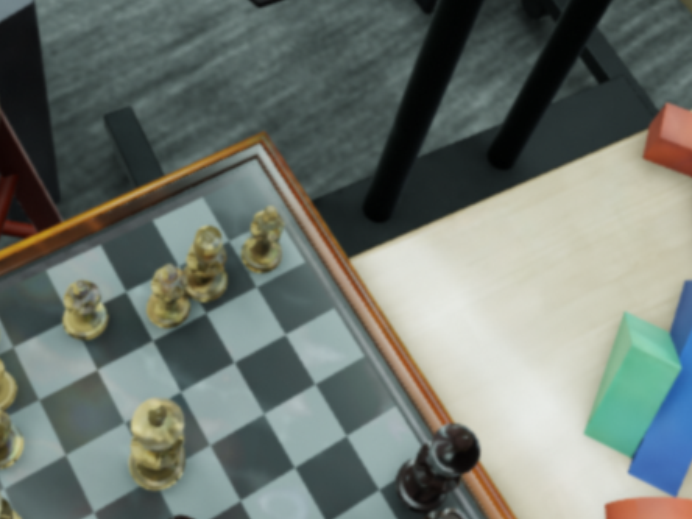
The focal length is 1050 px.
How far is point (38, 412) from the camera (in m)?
0.662
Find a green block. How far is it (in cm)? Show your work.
Pixel: (614, 423)
Edges: (615, 450), (657, 325)
Apparent span = sqrt((657 - 615)**2 + (450 - 325)**2) = 132 px
Real span ~ 9.9 cm
Distance = focal length * real span / apparent span = 1050 * 9.9 / 132 = 78.8 cm
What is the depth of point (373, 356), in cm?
72.0
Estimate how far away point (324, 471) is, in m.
0.674
